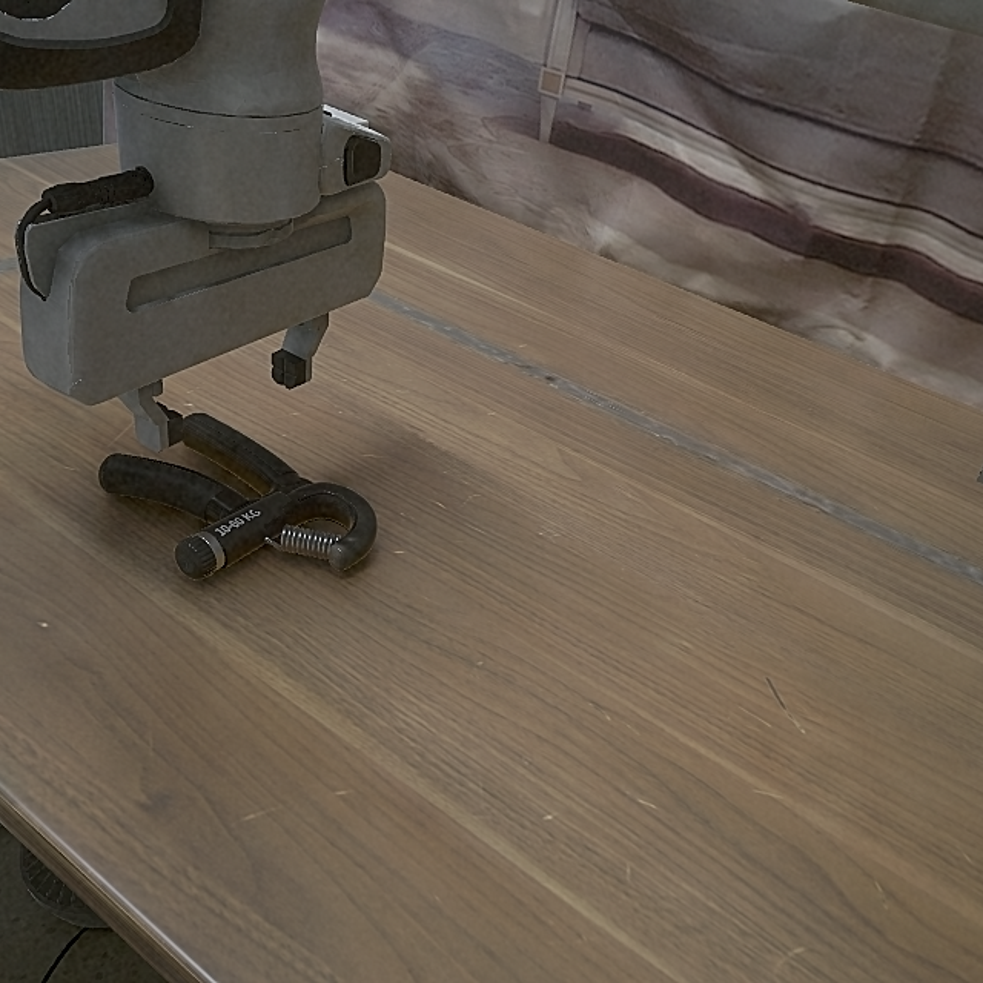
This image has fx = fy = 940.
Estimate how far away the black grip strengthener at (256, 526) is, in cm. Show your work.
Real size ≈ 14.6 cm
Endpoints: (116, 453), (342, 571)
Size in the image = √((342 − 116)² + (571 − 453)²) = 255 px
Distance from the camera = focal length × real size / size in the image = 940 × 14.6 / 255 = 53.8 cm
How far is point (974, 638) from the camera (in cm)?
56.2
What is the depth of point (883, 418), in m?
0.783
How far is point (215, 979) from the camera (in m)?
0.329
